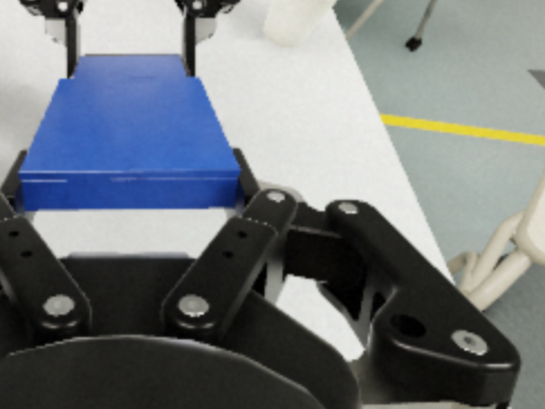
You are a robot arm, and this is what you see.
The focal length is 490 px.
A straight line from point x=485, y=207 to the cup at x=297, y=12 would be 141.0 cm long.
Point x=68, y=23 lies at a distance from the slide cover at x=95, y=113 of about 9.8 cm.
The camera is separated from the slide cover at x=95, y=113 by 18.7 cm.
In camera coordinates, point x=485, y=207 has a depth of 181.6 cm.
